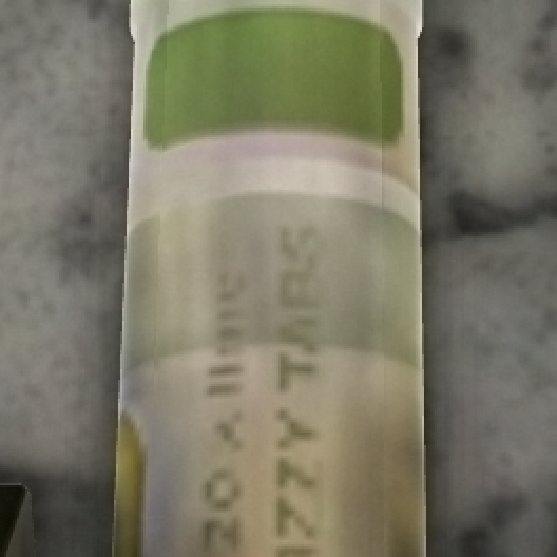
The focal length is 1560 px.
1. The point at (x=361, y=347) and the point at (x=520, y=159): how much farther off is the second one in centimeters? No need to be exact.
4
2. Distance, the point at (x=273, y=543) to the point at (x=239, y=43) in centimeters? No need to be exact.
5
3. How much is the distance from the point at (x=361, y=347) to the point at (x=477, y=524) in centimeters? No need to be exact.
3
4. How far does the point at (x=117, y=152) lie from the point of view of this shot in centimeters? No need to be exact.
17
